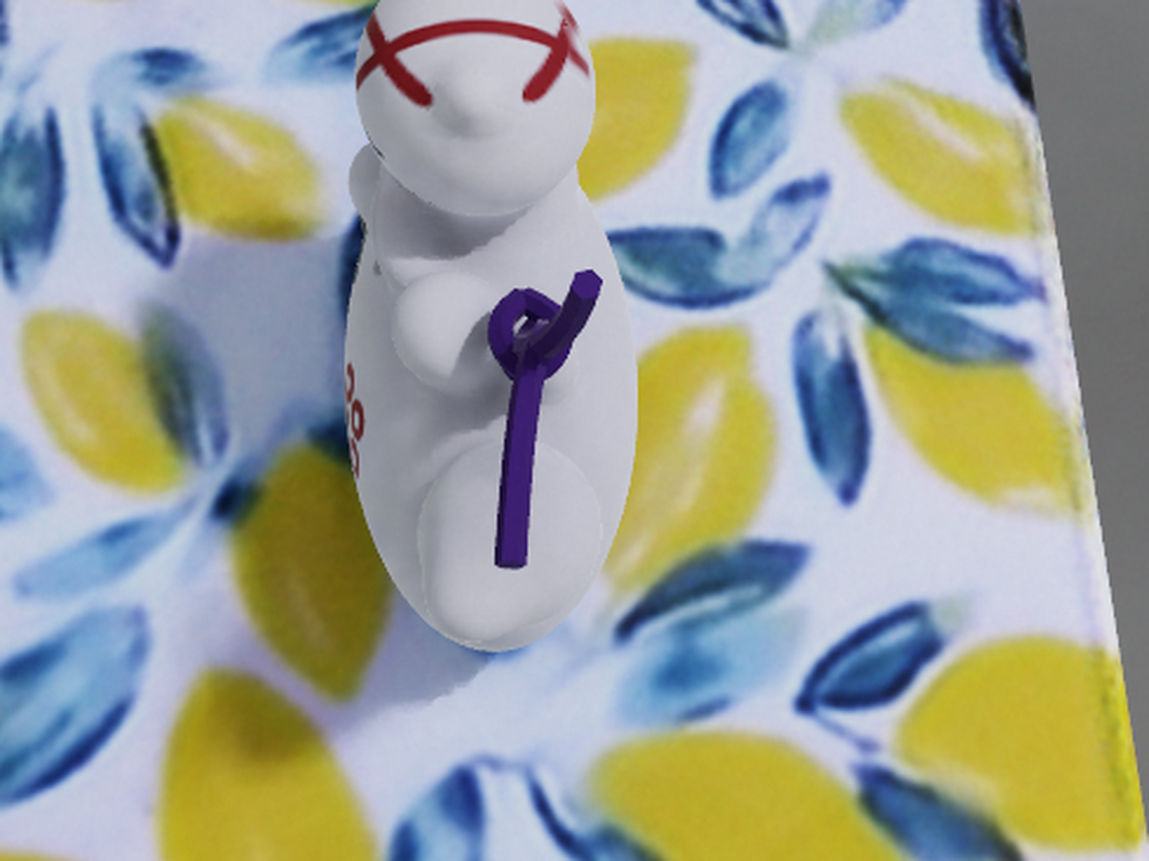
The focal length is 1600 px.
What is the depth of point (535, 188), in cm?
27.0
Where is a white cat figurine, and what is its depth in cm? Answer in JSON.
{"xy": [477, 207], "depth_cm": 27.1}
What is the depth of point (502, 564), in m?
0.224
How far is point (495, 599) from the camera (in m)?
0.251
